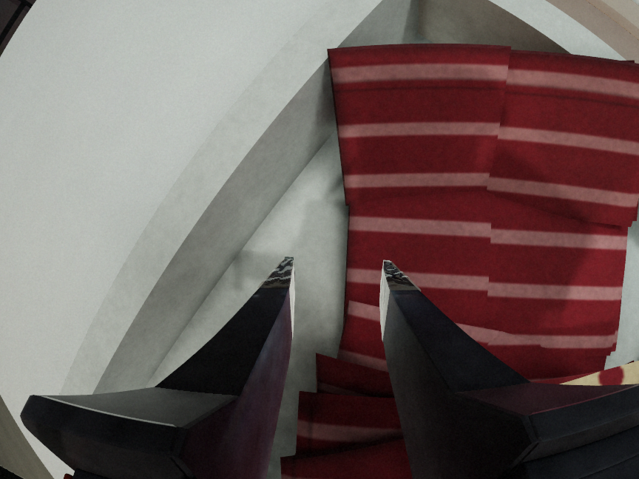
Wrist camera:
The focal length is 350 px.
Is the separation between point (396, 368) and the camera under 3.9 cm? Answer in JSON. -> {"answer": false}
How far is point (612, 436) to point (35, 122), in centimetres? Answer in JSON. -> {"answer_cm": 45.5}
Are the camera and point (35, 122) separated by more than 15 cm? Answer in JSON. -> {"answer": true}
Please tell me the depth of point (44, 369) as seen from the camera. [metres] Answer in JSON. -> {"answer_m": 0.251}
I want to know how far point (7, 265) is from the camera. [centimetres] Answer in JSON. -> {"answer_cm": 27.5}
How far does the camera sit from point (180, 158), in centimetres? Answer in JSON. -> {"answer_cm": 22.4}
